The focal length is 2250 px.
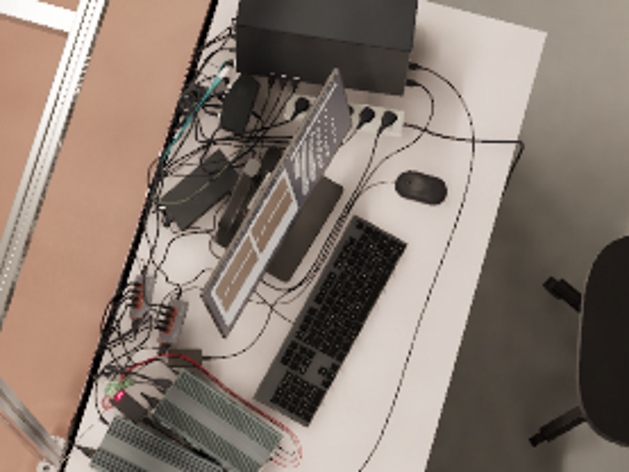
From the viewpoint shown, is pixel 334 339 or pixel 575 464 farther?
pixel 575 464

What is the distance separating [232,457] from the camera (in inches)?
179.98

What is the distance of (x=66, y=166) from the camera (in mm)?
4749

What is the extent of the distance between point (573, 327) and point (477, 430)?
340 millimetres

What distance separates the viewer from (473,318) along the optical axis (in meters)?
5.446

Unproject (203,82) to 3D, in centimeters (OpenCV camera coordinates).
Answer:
(-23.8, -32.8, 480.4)

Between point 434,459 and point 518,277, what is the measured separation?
0.489 m

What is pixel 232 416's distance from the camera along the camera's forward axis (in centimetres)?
459.0

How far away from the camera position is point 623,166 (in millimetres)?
5532

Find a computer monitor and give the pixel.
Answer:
(269, 203)

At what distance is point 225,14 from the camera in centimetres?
483.7

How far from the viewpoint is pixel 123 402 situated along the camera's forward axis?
4.623 m

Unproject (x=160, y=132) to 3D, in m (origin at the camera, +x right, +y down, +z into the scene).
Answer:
(-0.328, -0.220, 4.767)

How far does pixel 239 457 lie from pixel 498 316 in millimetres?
1090

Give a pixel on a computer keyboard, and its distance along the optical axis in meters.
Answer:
[341,282], 4.687 meters

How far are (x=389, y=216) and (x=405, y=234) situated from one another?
2.02 inches

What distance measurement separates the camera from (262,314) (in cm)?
469.8

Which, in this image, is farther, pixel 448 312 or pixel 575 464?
pixel 575 464
